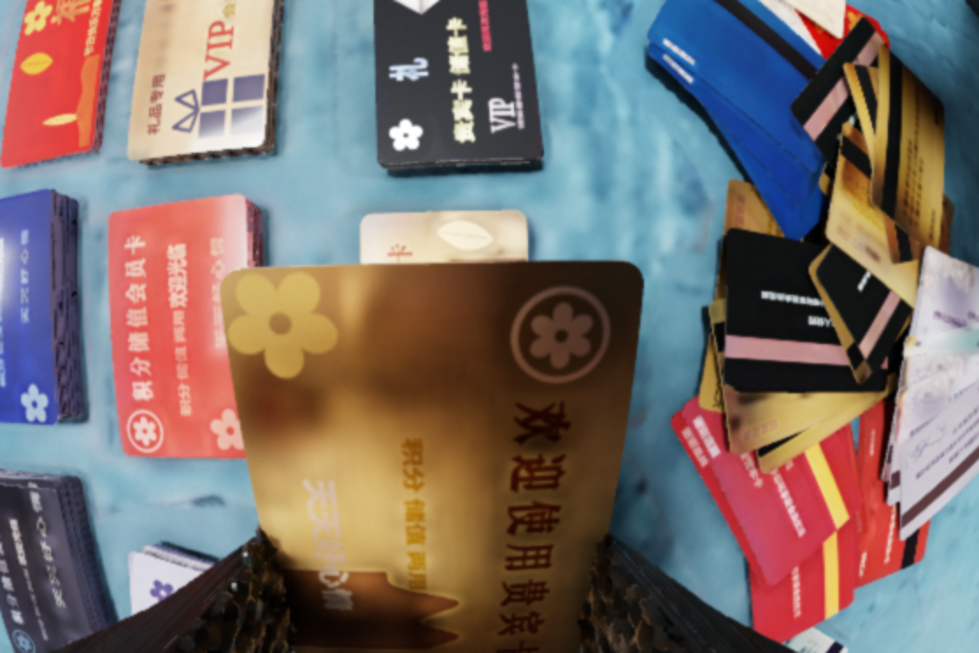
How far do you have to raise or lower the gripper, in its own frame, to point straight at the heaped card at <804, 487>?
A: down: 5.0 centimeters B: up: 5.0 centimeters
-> A
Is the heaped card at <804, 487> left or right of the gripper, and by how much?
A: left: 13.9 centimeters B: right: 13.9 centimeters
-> B
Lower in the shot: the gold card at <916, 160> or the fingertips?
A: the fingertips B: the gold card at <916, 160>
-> A
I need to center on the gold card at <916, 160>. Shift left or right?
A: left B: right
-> B
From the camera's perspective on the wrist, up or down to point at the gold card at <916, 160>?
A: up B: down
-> A
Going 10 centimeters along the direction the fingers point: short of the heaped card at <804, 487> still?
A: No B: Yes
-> A
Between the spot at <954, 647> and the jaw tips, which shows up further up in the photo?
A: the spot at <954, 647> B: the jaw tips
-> B
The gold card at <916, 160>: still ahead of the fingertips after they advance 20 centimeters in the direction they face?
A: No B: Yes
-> A
